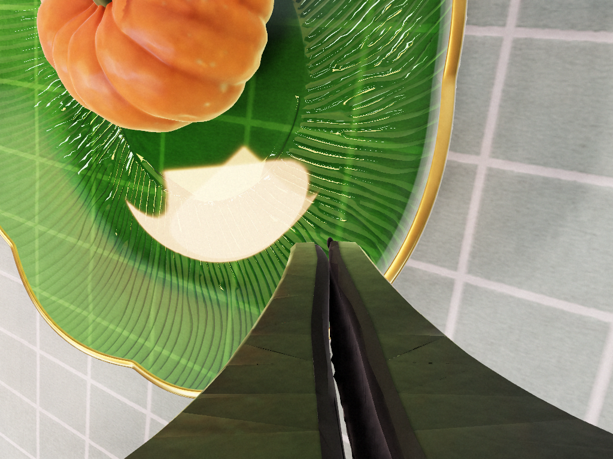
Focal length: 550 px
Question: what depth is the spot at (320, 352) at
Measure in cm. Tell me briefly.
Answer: 7.3 centimeters from the camera.

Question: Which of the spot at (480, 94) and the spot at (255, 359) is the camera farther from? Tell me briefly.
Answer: It would be the spot at (480, 94).

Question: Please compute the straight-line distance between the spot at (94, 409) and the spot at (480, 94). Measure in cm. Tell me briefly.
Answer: I'd say 26.5 centimeters.

